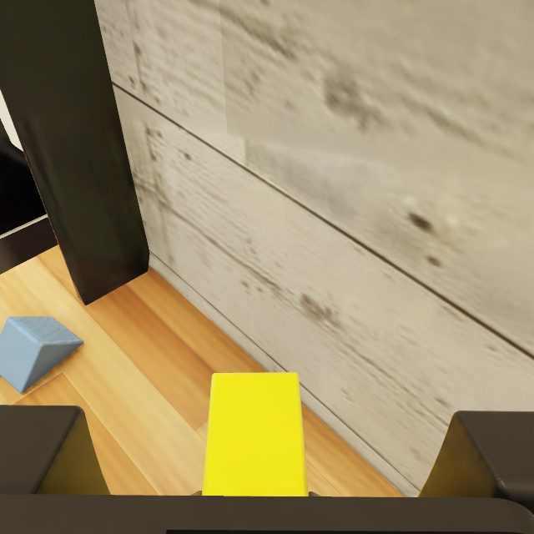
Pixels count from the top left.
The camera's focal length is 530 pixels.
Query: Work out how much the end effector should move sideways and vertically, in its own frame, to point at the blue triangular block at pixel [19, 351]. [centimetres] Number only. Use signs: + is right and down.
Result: [-11.8, 2.6]
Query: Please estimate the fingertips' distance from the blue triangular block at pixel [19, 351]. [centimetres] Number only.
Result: 16.7
